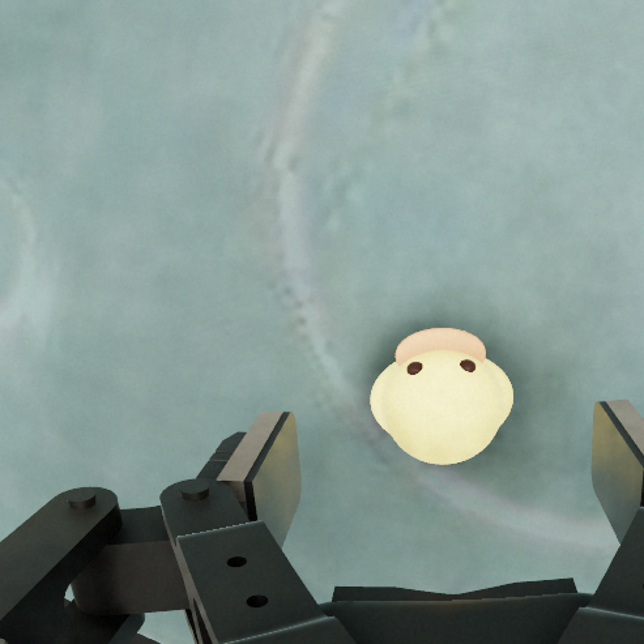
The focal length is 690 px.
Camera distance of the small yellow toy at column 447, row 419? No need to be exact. ~16 cm
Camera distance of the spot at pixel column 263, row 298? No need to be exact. ~19 cm
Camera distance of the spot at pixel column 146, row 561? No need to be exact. ~11 cm
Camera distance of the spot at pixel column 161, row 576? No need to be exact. ~11 cm
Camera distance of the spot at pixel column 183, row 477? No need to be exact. ~21 cm
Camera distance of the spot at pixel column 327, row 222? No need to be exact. ~19 cm
